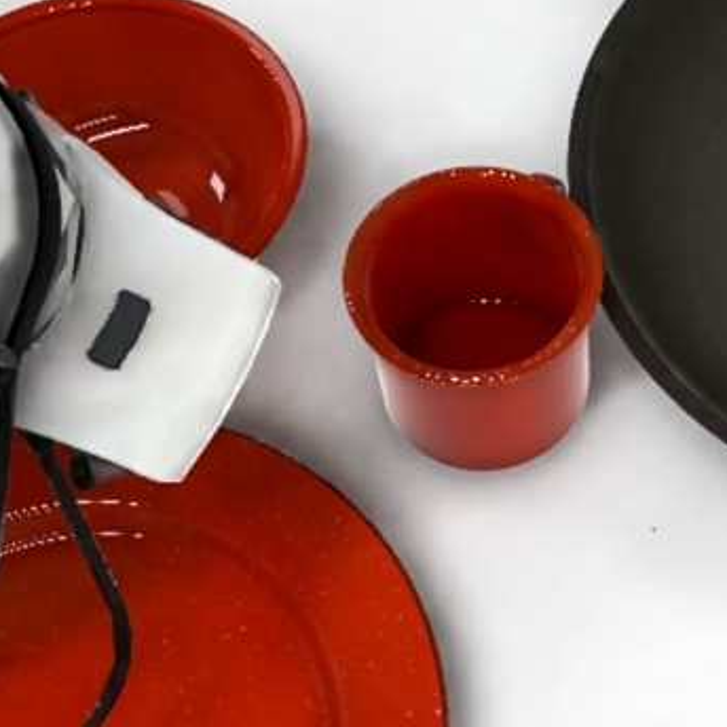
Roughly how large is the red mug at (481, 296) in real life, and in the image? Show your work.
True size ≈ 11.3 cm
Edge pixels: (432, 173), (543, 453)
Size in pixels = √((543 - 432)² + (453 - 173)²) = 301 px
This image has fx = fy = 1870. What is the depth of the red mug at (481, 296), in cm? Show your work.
Depth = focal length · true size / size in pixels = 1870 · 11.3 / 301 = 70.2 cm
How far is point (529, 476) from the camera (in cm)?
71.6
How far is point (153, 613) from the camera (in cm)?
66.9
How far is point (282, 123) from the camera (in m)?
0.733
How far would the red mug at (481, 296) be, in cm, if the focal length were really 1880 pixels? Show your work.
Depth = focal length · true size / size in pixels = 1880 · 11.3 / 301 = 70.6 cm
